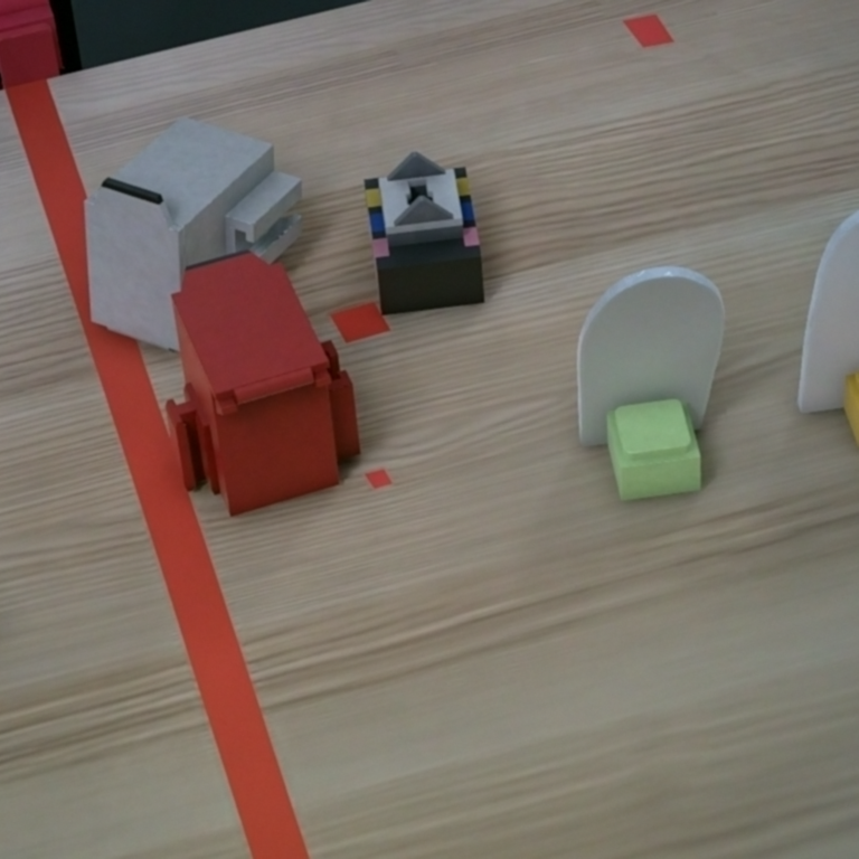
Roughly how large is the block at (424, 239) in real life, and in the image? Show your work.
True size ≈ 6.7 cm
Opposite edges: (412, 152), (434, 309)
Size in the image = √((434 − 412)² + (309 − 152)²) = 159 px
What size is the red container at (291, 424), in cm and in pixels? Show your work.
True size ≈ 10.1 cm
Opposite edges: (216, 257), (286, 501)
Size in the image = √((286 − 216)² + (501 − 257)²) = 254 px
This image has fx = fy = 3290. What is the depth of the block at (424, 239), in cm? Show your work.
Depth = focal length × true size ÷ size in the image = 3290 × 6.7 ÷ 159 = 138.6 cm
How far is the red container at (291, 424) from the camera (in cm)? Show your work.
Depth = focal length × true size ÷ size in the image = 3290 × 10.1 ÷ 254 = 130.8 cm
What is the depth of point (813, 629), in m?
1.245
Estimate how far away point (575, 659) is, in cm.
124.6
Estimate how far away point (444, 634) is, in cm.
126.0
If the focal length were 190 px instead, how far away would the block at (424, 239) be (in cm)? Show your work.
Depth = focal length × true size ÷ size in the image = 190 × 6.7 ÷ 159 = 8.0 cm
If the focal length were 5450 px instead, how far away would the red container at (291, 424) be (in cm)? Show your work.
Depth = focal length × true size ÷ size in the image = 5450 × 10.1 ÷ 254 = 216.7 cm
